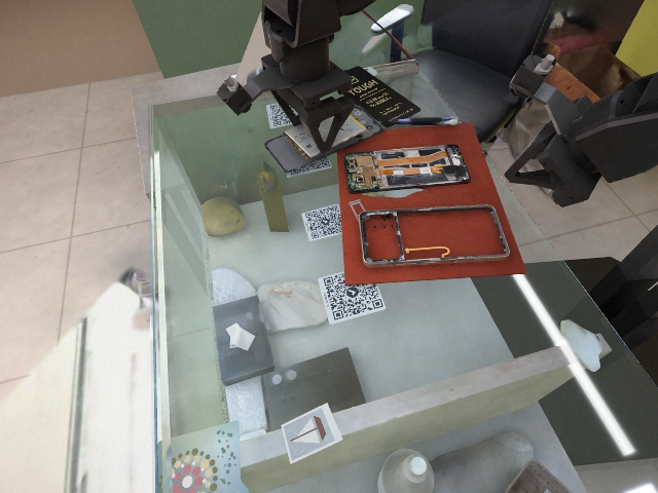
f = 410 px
I'd like the distance from the camera to the red mat at <419, 137>. Answer in a sentence.
The distance between the camera and the red mat at <419, 137> comes out to 58.3 centimetres.

Distance, the red mat at <419, 137> to the point at <506, 228>? Answer in a sentence.
The direct distance between the red mat at <419, 137> and the point at <506, 228> works out to 18.9 centimetres.

Which has the larger depth value, the point at <611, 124> or the point at <506, 228>? Answer in a sentence.
Between the point at <611, 124> and the point at <506, 228>, the object deeper in the scene is the point at <506, 228>.

Along the viewing direction, how far away is the point at <342, 213>? Answer in a sentence.
From the viewpoint of this photo, the point at <342, 213> is 50.8 centimetres away.

